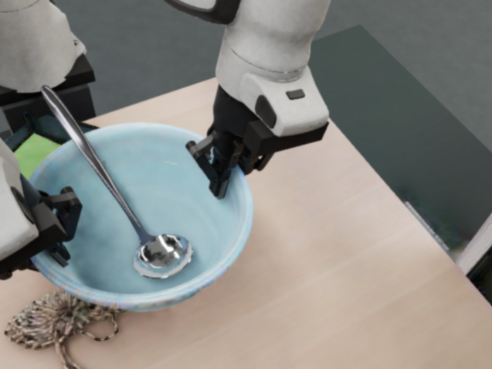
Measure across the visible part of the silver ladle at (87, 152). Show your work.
True span ≈ 15.2 cm
Endpoints: (43, 85), (116, 195)
Span in pixels = √((116 − 43)² + (195 − 85)²) = 132 px
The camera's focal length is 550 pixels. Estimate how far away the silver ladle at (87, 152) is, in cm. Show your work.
Distance from the camera = focal length × true span / span in pixels = 550 × 15.2 / 132 = 63.3 cm
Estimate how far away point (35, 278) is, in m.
0.76
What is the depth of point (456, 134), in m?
2.04
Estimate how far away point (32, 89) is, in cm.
90.0
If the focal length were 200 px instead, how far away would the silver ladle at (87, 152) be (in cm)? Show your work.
Distance from the camera = focal length × true span / span in pixels = 200 × 15.2 / 132 = 23.0 cm
